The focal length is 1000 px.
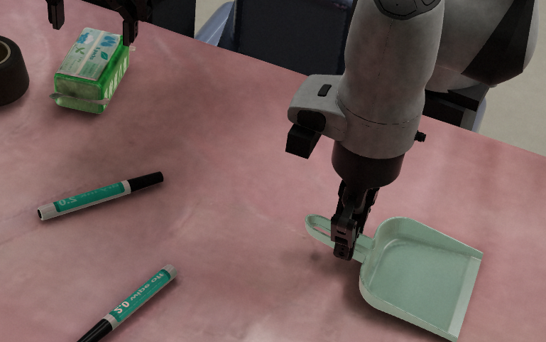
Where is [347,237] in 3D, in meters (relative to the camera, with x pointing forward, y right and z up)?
(1.060, 0.079, -0.070)

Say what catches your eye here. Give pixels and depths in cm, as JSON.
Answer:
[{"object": "green dustpan", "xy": [424, 275], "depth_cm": 115.2}, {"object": "marker pen", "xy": [110, 191], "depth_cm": 118.8}]

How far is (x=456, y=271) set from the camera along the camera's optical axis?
1.16 meters

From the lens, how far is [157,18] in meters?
1.57

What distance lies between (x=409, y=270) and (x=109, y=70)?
463 millimetres

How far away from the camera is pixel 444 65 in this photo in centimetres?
101.4

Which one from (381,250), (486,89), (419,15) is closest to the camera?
(419,15)

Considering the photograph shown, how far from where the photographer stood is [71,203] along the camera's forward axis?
116.7 cm

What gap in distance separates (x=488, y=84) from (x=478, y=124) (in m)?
1.01

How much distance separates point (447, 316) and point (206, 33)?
1086 mm

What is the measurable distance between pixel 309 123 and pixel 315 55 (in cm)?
61.6

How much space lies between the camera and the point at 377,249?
117.0cm

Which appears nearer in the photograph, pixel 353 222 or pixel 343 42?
pixel 353 222

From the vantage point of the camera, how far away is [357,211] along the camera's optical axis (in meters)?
1.07

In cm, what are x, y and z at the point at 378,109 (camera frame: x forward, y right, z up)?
(96.2, 10.1, 5.9)

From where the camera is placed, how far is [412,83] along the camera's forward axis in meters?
0.94

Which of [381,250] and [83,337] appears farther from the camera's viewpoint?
[381,250]

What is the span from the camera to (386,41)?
911mm
